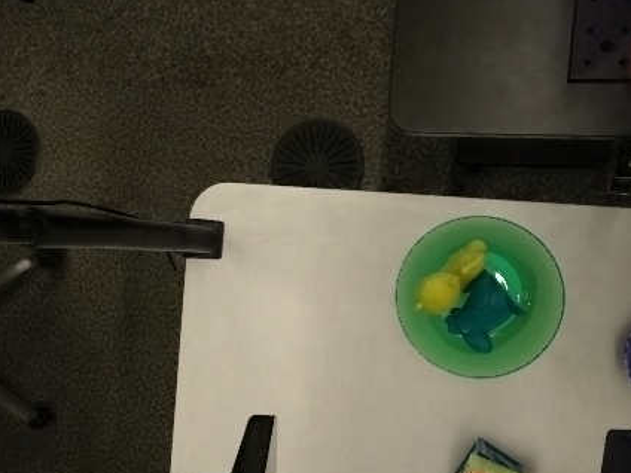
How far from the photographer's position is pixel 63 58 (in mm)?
1524

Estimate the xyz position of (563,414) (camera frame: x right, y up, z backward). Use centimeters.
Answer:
(25.4, -18.2, -58.7)

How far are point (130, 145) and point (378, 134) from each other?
617 mm

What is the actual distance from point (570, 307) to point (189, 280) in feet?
1.404

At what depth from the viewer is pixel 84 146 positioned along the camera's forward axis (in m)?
1.498

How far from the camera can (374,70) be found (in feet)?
4.277

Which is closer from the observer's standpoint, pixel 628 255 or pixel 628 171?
pixel 628 171

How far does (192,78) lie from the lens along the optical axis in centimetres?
142.2

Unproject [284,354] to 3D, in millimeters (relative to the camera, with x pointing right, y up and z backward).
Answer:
(-35, -138, -670)

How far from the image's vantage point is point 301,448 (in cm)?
66.0

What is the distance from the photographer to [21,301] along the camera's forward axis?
5.037 feet

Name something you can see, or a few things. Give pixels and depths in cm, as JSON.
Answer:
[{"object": "dark teal toy", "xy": [466, 322], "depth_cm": 57.4}, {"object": "dark blue block", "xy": [503, 460], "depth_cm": 57.4}, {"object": "yellow toy", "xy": [463, 262], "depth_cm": 57.2}]

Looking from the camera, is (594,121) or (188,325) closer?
(594,121)

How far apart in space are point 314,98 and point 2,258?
933 millimetres

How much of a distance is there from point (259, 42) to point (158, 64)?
0.262 metres

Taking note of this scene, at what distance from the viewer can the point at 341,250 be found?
25.87 inches

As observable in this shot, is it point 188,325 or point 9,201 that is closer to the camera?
point 9,201

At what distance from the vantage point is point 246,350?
0.683 meters
